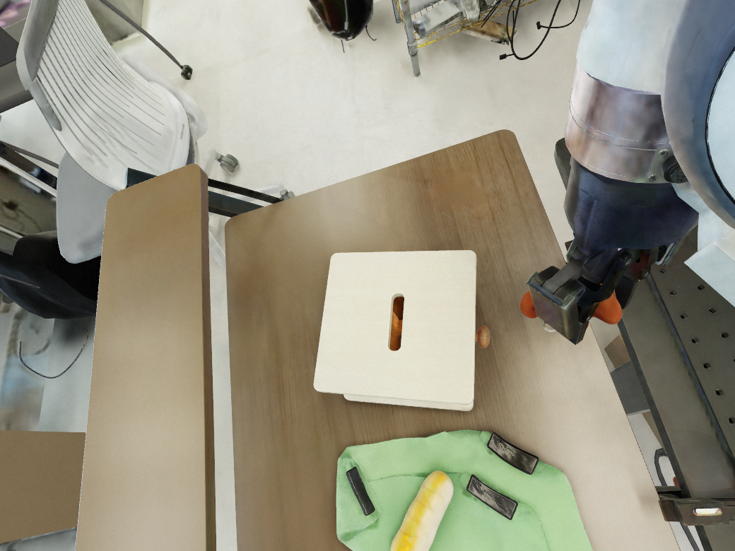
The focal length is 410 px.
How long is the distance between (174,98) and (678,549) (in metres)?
1.323

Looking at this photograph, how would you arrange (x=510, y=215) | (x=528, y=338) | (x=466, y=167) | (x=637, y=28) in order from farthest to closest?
(x=466, y=167) > (x=510, y=215) > (x=528, y=338) > (x=637, y=28)

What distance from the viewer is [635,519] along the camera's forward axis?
0.377 metres

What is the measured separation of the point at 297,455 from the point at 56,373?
4.972 ft

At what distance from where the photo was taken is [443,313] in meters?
0.385

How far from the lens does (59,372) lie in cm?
149.7

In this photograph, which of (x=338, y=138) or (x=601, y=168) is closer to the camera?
(x=601, y=168)

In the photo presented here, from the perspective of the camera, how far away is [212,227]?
1.578 meters

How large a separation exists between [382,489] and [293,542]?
4.76 inches

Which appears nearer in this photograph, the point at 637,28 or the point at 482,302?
the point at 637,28

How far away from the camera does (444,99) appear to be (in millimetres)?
1530

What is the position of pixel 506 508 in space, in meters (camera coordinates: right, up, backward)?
(0.139, -0.233, -0.398)

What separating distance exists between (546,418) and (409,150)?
1.213m

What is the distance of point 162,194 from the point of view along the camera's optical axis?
1.711 feet

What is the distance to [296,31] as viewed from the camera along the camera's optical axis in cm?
188.3

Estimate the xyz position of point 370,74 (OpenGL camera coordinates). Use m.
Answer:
(0.012, 0.801, -1.670)

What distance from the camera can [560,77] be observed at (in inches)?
56.82
